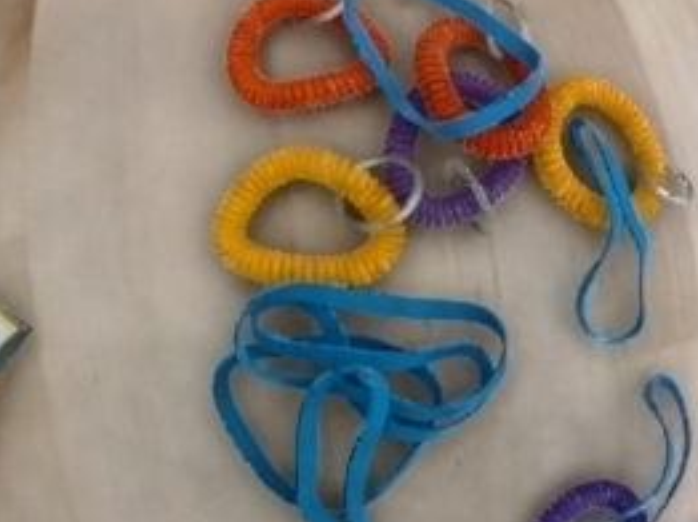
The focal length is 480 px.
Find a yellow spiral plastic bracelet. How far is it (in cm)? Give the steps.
Pixel: (281, 171)
Endpoints: (216, 213), (401, 219)
Apparent size = √((401 - 216)² + (219 - 213)²) = 185 px
Actual size ≈ 5.2 cm
Distance = focal length · actual size / apparent size = 480 · 5.2 / 185 = 13.5 cm
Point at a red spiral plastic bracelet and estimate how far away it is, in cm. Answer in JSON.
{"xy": [238, 81], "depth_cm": 13.4}
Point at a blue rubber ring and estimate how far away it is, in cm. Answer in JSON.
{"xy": [384, 78], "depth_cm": 13.0}
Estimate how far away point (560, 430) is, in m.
0.137
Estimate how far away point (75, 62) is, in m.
0.144
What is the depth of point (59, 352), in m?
0.138
